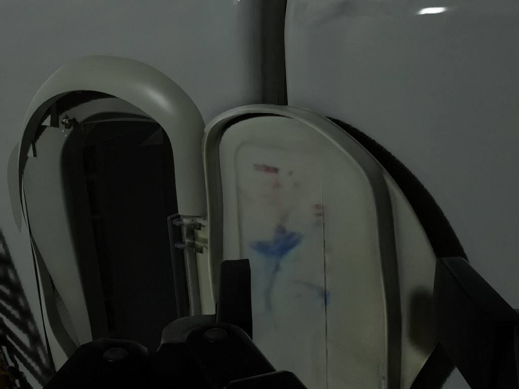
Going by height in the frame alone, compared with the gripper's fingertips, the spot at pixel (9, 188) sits higher.
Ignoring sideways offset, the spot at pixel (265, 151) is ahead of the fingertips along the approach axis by 3 inches.
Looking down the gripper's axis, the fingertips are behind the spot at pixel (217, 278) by 4 inches.
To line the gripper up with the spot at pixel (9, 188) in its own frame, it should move 6 inches to the left and 1 inch down.
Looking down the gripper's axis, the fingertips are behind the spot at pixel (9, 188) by 7 inches.
